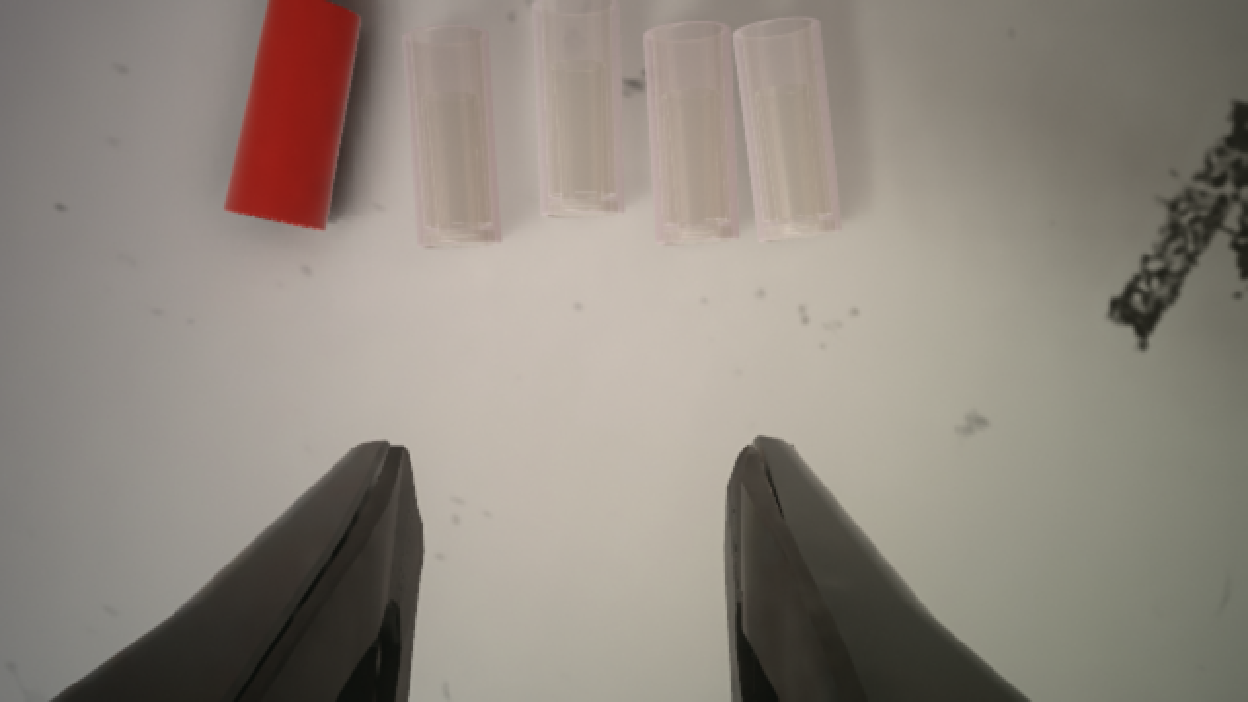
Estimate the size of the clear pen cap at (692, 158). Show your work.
Actual size: about 3.7 cm
Opposite edges: (686, 21), (697, 243)
Apparent size = sqrt((697 - 686)^2 + (243 - 21)^2) = 222 px
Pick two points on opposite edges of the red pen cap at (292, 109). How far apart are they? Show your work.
Actual size: about 1.7 cm
Opposite edges: (245, 100), (344, 120)
Apparent size = sqrt((344 - 245)^2 + (120 - 100)^2) = 101 px
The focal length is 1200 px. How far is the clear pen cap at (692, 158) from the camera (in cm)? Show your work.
Depth = focal length * actual size / apparent size = 1200 * 3.7 / 222 = 20.0 cm
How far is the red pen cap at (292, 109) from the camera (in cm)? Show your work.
Depth = focal length * actual size / apparent size = 1200 * 1.7 / 101 = 20.2 cm
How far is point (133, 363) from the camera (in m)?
0.219
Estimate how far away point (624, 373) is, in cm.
21.9
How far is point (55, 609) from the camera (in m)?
0.221
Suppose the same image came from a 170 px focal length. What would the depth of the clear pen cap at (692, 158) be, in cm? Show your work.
Depth = focal length * actual size / apparent size = 170 * 3.7 / 222 = 2.8 cm
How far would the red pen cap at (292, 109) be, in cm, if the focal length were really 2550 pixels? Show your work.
Depth = focal length * actual size / apparent size = 2550 * 1.7 / 101 = 42.9 cm
